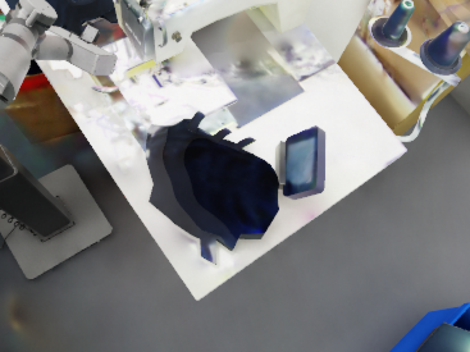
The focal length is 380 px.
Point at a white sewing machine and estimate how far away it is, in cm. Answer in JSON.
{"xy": [159, 30], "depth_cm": 109.3}
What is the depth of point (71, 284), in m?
2.015
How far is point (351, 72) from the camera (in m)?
1.883
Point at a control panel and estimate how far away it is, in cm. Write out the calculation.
Position in the image: (296, 177)
Opposite edges: (300, 131), (300, 198)
Span in the image = 198 - 131 = 67 px
Physical span ≈ 22.1 cm
Depth = focal length × physical span / span in the image = 380 × 22.1 / 67 = 125.3 cm
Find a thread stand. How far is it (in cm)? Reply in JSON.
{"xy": [447, 77], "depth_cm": 132.3}
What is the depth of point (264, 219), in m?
1.170
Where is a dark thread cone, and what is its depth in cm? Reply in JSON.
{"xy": [405, 5], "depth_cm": 119.6}
